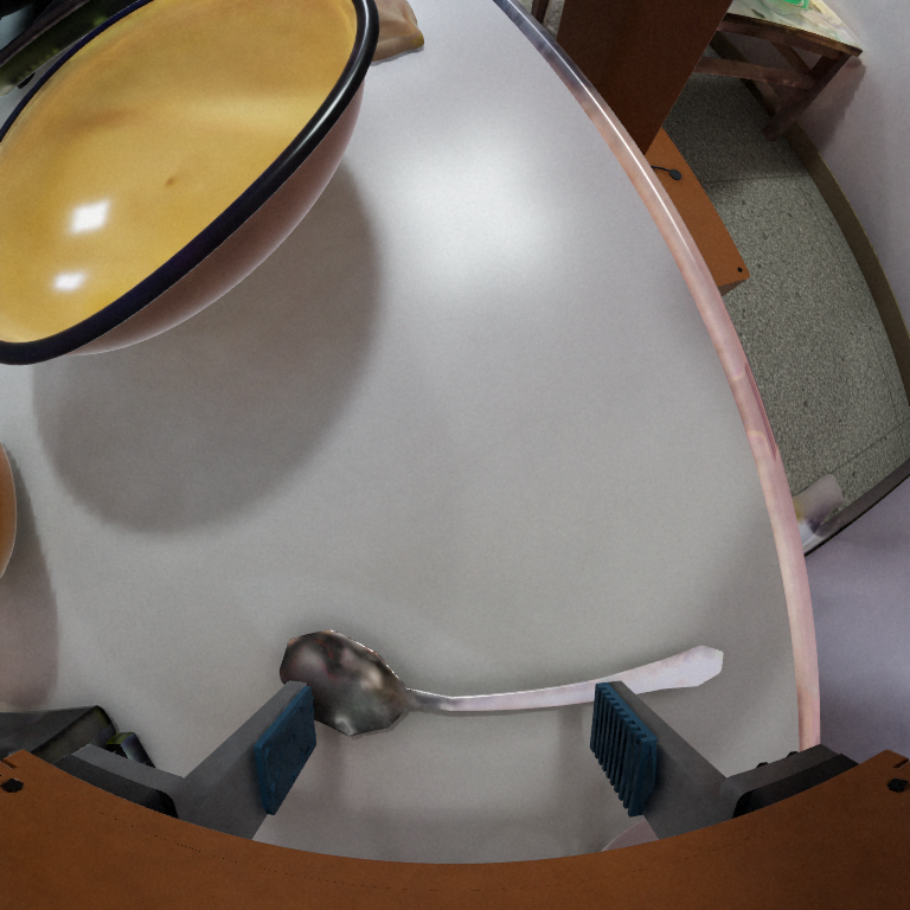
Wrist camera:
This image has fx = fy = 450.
**Question:** gripper-frame offset to the spot at pixel column 251, row 138? Reply in plain English.
**Answer:** You'd move 10 cm left, 23 cm up and 1 cm forward.

**Question:** the move, not forward, that aims the claw at the spot at pixel column 159, row 224? Reply in plain English.
**Answer:** 14 cm left and 19 cm up in the end effector's frame.

**Question:** The metal spoon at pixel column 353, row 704, relative to the gripper: left side or right side? Reply in plain English.
**Answer:** My answer: left.

**Question:** Work out how far the gripper fingertips are from the spot at pixel column 151, row 146. Reply in plain English.
**Answer:** 29 cm from the fingertips.

**Question:** Is the gripper going to be short of the metal spoon even after moving 7 cm in the direction it points? Answer yes or no.
**Answer:** no

**Question:** If the end effector travels 4 cm straight along where it's pointed, does it stop short of the spot at pixel column 159, row 224? Answer yes or no.
**Answer:** no

